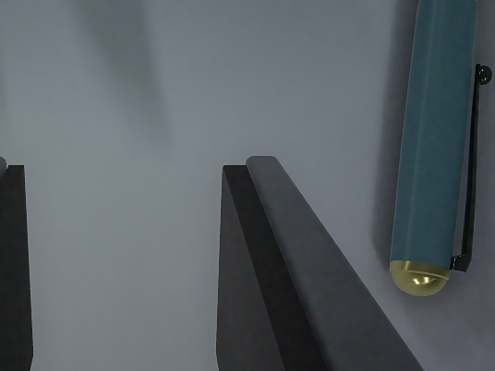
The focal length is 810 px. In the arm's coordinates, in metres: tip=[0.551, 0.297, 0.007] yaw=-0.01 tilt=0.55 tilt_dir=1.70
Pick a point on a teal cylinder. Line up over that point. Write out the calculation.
Teal cylinder: at (440, 11)
Going straight down, the gripper lands at: (154, 291)
Error right in the image ≈ 0.057 m
Error up in the image ≈ 0.054 m
Image right, in the arm's axes = (cos(yaw), sin(yaw)) = (cos(-0.01), sin(-0.01)) = (1.000, -0.010)
Image up, in the arm's axes = (-sin(yaw), cos(yaw)) = (0.010, 1.000)
Move = error right · image right + error up · image up = 0.057 · (1.000, -0.010) + 0.054 · (0.010, 1.000) = (0.058, 0.053) m
Goal = tip + move = (0.551, 0.297) + (0.058, 0.053) = (0.609, 0.350) m
Distance to move = √(0.058² + 0.053²) = 0.079 m
Already lined up (within 0.02 m)? 0.079 ≥ 0.02, so no
